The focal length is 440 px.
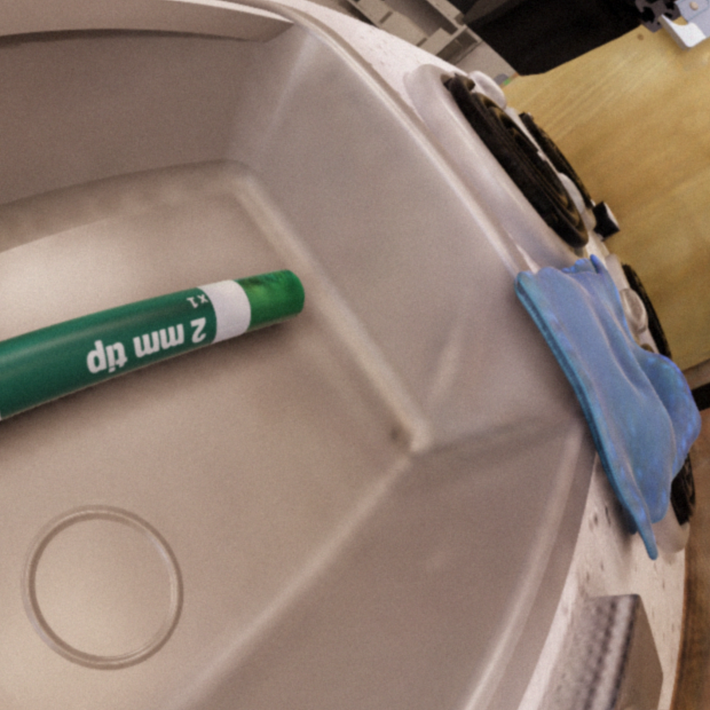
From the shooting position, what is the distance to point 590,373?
11.8 cm

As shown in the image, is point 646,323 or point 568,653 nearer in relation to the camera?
point 568,653

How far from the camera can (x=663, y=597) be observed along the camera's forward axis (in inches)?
5.91

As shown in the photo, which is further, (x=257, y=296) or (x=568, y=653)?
(x=257, y=296)

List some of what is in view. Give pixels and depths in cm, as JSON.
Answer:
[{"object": "blue cloth", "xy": [582, 338], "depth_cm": 12.6}, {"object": "green marker", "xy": [87, 359], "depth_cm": 8.6}]

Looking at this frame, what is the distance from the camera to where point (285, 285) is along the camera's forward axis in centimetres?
13.6

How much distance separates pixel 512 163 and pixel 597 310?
0.211ft

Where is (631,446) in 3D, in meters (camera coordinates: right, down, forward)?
(0.099, 0.030, 0.131)

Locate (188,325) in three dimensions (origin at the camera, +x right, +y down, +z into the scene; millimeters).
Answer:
(-43, -8, 108)

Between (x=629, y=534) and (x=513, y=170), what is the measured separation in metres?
0.14

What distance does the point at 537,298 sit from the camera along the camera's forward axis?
11.7 cm

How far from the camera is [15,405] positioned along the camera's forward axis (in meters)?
0.07

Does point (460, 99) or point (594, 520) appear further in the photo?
point (460, 99)

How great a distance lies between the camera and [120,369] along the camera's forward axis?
96mm

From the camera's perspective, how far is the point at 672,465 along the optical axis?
0.479 ft

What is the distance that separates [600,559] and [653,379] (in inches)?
3.92

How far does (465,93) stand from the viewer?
0.16 meters

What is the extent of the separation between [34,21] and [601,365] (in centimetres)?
18.6
